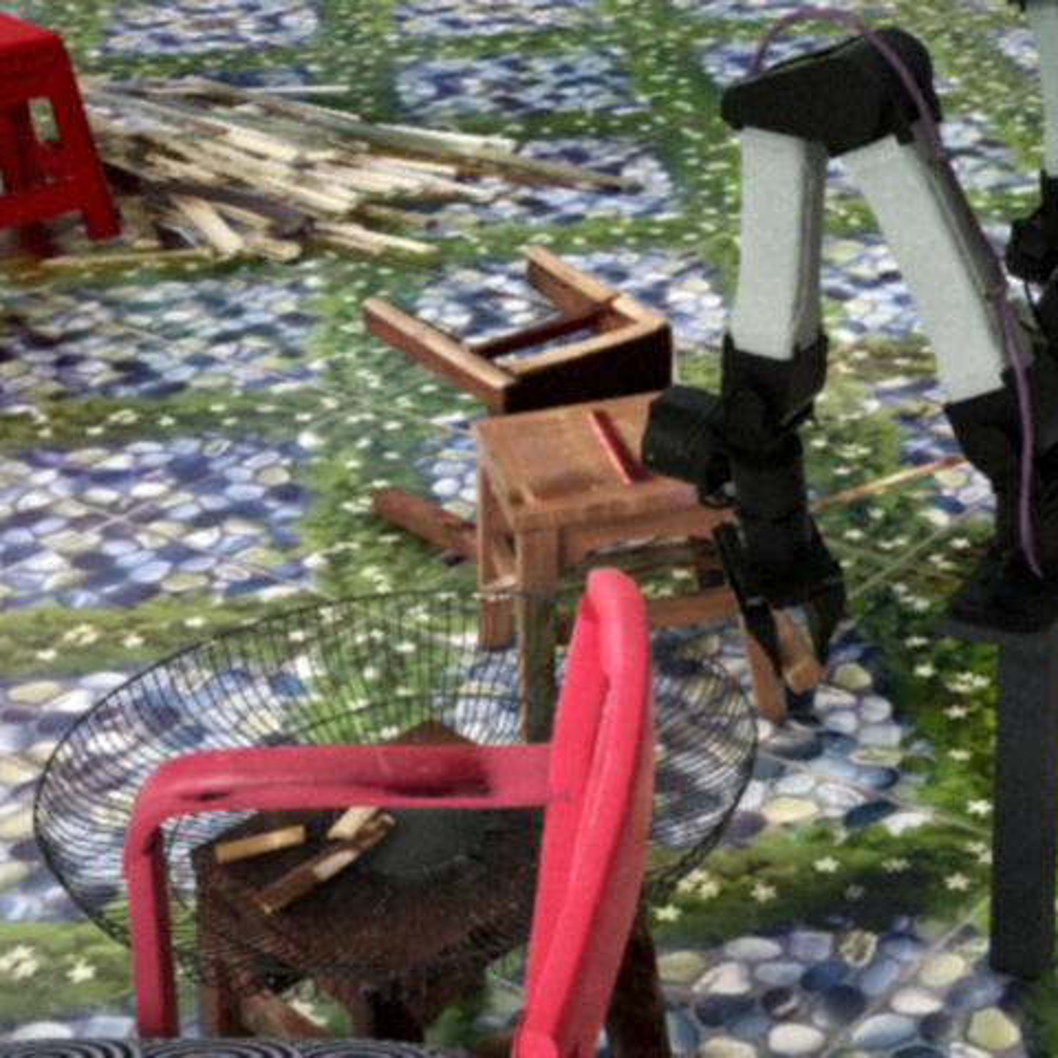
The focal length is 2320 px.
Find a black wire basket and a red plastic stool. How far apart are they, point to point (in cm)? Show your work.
Black wire basket: at (417, 827), depth ≈ 162.8 cm
Red plastic stool: at (7, 45), depth ≈ 331.0 cm
Difference across the image ≈ 126.0 cm
Depth difference = 331.0 − 162.8 = 168.2 cm
Total distance = √(difference across the image² + depth difference²) = √(126.0² + 168.2²) = 210.2 cm
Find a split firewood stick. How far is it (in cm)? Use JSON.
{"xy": [342, 854], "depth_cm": 158.4}
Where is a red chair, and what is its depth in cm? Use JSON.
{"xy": [587, 878], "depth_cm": 90.3}
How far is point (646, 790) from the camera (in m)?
0.989
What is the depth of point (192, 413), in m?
2.900
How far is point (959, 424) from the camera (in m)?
1.670
